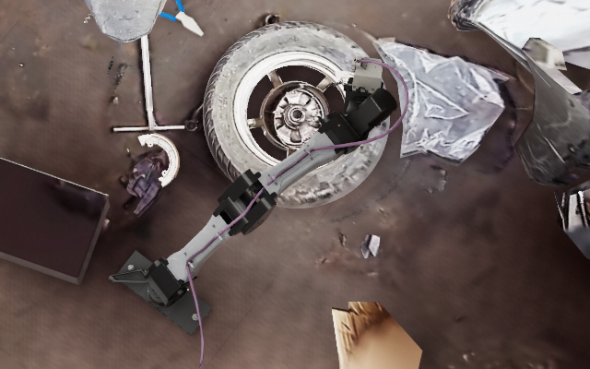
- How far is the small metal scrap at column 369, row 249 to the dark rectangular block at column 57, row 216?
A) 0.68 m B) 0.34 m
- A)
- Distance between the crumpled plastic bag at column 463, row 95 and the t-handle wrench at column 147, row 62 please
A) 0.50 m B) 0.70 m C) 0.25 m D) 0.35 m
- B)
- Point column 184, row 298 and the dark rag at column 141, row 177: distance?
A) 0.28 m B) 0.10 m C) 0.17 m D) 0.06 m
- A)
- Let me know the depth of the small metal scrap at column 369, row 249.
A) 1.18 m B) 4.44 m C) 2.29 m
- B)
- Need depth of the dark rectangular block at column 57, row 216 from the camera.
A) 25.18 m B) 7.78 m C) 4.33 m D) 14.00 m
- C)
